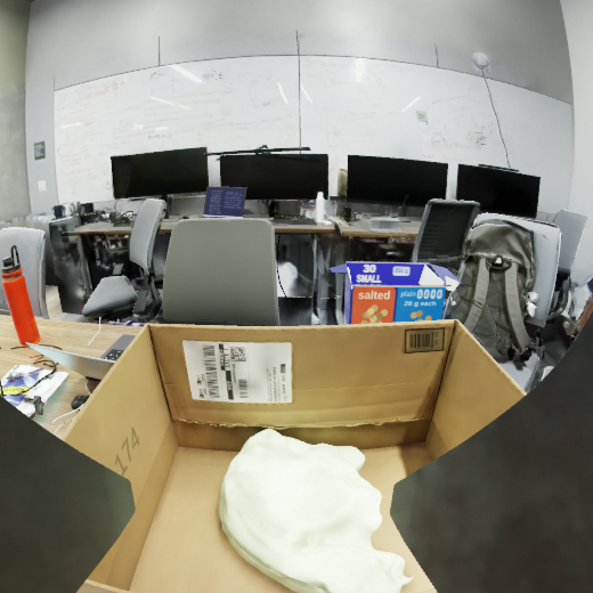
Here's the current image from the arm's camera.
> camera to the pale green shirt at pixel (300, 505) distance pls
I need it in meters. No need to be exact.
0.37 meters, roughly.
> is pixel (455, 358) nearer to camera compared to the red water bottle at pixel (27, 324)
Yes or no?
Yes.
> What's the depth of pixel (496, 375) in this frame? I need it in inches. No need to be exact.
It's about 14 inches away.
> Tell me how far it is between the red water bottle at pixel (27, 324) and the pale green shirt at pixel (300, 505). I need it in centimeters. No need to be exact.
I get 93 centimeters.
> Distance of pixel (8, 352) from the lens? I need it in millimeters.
Roughly 756 millimeters from the viewpoint.
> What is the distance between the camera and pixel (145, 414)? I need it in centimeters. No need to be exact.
Close to 41 centimeters.
